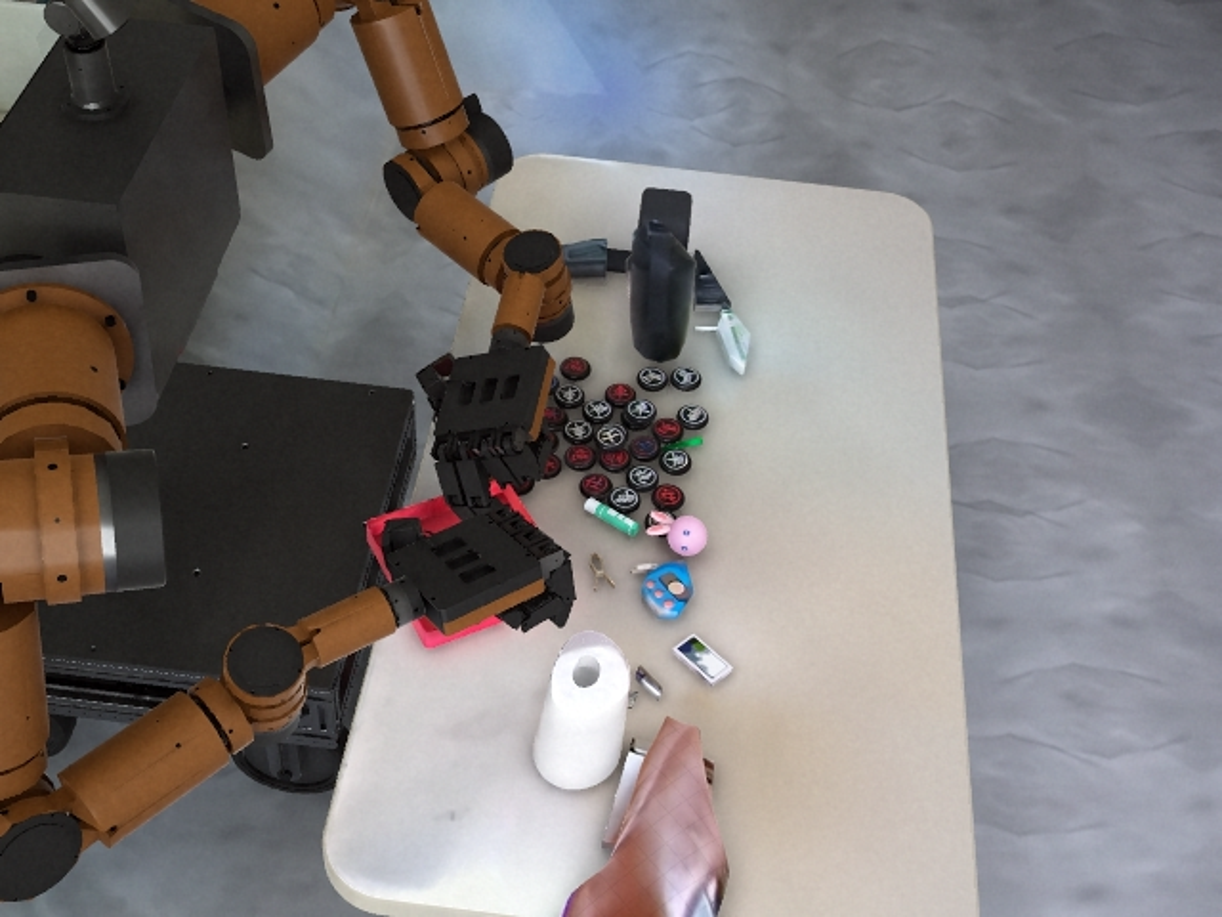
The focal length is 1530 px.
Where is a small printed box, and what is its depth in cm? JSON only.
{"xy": [715, 665], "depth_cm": 184.1}
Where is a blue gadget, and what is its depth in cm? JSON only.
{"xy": [669, 591], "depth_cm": 190.6}
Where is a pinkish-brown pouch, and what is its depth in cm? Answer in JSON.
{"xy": [663, 841], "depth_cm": 161.9}
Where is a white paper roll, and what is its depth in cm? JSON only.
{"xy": [596, 669], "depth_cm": 169.9}
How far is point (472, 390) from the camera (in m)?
1.830
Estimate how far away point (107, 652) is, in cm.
188.4
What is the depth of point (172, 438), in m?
2.139
